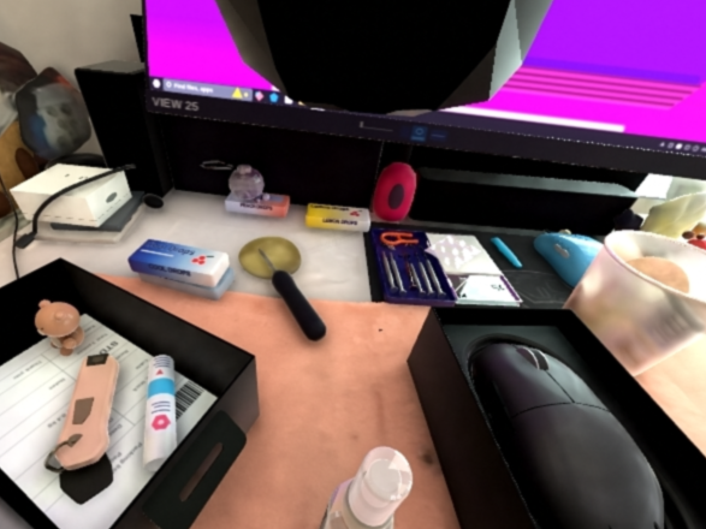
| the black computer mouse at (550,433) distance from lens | 17.2 cm |
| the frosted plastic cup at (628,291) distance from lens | 26.7 cm |
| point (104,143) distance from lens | 38.1 cm |
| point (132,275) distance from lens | 30.7 cm |
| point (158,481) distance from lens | 12.0 cm |
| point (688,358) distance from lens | 34.3 cm |
